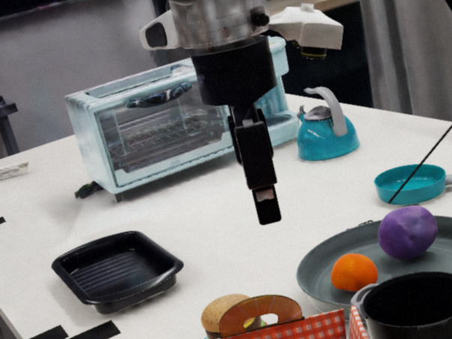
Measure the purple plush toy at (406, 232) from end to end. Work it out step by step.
Physical span ≈ 7.7 cm
Endpoints: (386, 253), (428, 210)
Apparent span = √((428 - 386)² + (253 - 210)²) = 60 px
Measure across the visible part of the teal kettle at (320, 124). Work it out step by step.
Physical span ≈ 10.0 cm
Endpoints: (301, 124), (353, 124)
Apparent span = 353 - 301 = 52 px
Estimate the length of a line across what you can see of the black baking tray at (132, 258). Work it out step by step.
Physical span ≈ 14.9 cm
Endpoints: (71, 290), (166, 250)
Apparent span = √((166 - 71)² + (290 - 250)²) = 103 px
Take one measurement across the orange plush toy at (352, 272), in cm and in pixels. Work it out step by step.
Physical span ≈ 5.7 cm
Endpoints: (331, 272), (377, 272)
Apparent span = 377 - 331 = 46 px
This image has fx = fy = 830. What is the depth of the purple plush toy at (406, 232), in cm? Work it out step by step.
Distance from the camera = focal length × physical span / apparent span = 830 × 7.7 / 60 = 106.5 cm
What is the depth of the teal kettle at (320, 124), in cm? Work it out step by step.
Distance from the camera = focal length × physical span / apparent span = 830 × 10.0 / 52 = 159.6 cm
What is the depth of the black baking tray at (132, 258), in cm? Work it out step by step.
Distance from the camera = focal length × physical span / apparent span = 830 × 14.9 / 103 = 120.1 cm
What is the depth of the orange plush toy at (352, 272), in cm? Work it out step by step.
Distance from the camera = focal length × physical span / apparent span = 830 × 5.7 / 46 = 102.8 cm
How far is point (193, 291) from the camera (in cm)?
114.8
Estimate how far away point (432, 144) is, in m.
1.53
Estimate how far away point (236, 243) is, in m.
1.28
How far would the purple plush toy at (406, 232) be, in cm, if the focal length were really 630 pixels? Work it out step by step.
Distance from the camera = focal length × physical span / apparent span = 630 × 7.7 / 60 = 80.8 cm
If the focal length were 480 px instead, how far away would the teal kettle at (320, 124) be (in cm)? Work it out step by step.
Distance from the camera = focal length × physical span / apparent span = 480 × 10.0 / 52 = 92.3 cm
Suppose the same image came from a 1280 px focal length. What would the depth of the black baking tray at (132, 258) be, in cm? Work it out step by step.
Distance from the camera = focal length × physical span / apparent span = 1280 × 14.9 / 103 = 185.2 cm
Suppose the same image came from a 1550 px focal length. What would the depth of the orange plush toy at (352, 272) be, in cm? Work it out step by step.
Distance from the camera = focal length × physical span / apparent span = 1550 × 5.7 / 46 = 192.1 cm
